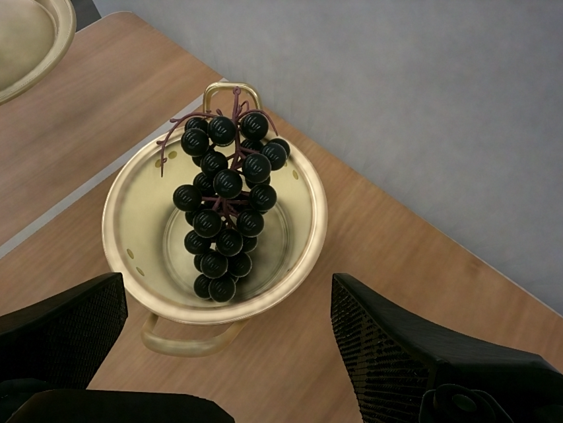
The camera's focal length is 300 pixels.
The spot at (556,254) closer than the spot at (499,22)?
No.
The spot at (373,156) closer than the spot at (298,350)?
No.
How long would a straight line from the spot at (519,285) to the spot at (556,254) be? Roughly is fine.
About 2 inches.
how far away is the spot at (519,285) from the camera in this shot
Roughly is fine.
About 11 inches.
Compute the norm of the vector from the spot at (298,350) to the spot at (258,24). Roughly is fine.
About 11 inches.
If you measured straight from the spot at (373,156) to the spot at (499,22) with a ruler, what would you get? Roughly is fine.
About 5 inches.
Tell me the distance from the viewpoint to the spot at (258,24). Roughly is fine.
About 11 inches.
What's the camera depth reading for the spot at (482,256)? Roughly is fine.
About 11 inches.
